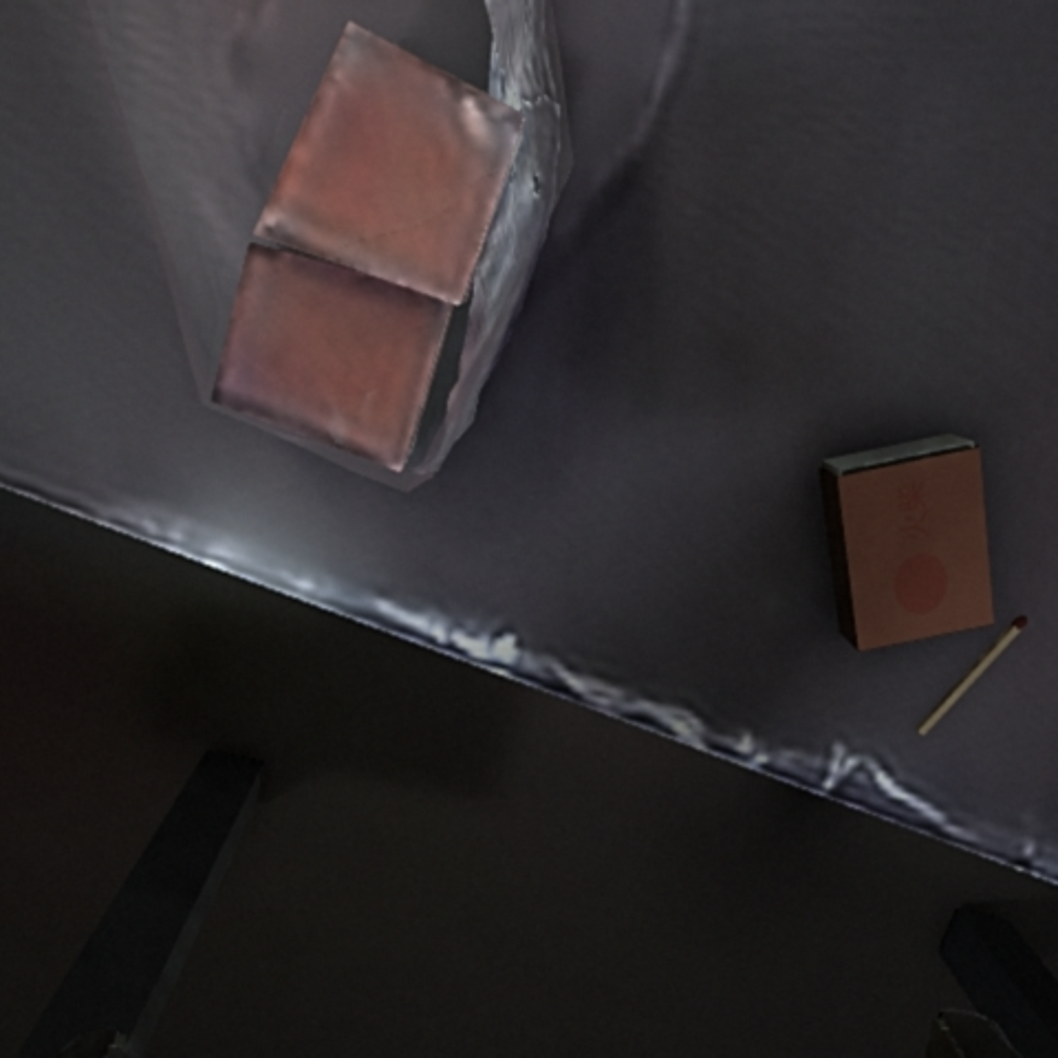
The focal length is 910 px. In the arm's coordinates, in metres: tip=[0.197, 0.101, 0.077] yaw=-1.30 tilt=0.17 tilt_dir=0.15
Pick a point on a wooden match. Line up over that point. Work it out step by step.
Wooden match: at (1008, 631)
Where the gripper would land: (508, 578)
Offset right in the image: about 0.135 m
Offset up in the image: about -0.019 m
Image right, in the arm's axes = (cos(yaw), sin(yaw)) = (cos(-1.30), sin(-1.30)) = (0.267, -0.964)
Image up, in the arm's axes = (-sin(yaw), cos(yaw)) = (0.964, 0.267)
Move = offset right * image right + offset up * image up = 0.135 * (0.267, -0.964) + (-0.019) * (0.964, 0.267) = (0.018, -0.135) m
New position = tip + move = (0.197, 0.101) + (0.018, -0.135) = (0.215, -0.034) m
Length of the move = sqrt(0.018^2 + (-0.135)^2) = 0.136 m
Already lined up (within 0.02 m)? 0.136 >= 0.02, so no
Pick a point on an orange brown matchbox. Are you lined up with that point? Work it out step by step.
Orange brown matchbox: at (918, 567)
Where the gripper would land: (508, 578)
Offset right in the image: about 0.103 m
Offset up in the image: about 0.005 m
Image right, in the arm's axes = (cos(yaw), sin(yaw)) = (cos(-1.30), sin(-1.30)) = (0.267, -0.964)
Image up, in the arm's axes = (-sin(yaw), cos(yaw)) = (0.964, 0.267)
Move = offset right * image right + offset up * image up = 0.103 * (0.267, -0.964) + 0.005 * (0.964, 0.267) = (0.032, -0.098) m
New position = tip + move = (0.197, 0.101) + (0.032, -0.098) = (0.229, 0.003) m
Length of the move = sqrt(0.032^2 + (-0.098)^2) = 0.103 m
Lined up (within 0.02 m)? 0.103 >= 0.02, so no
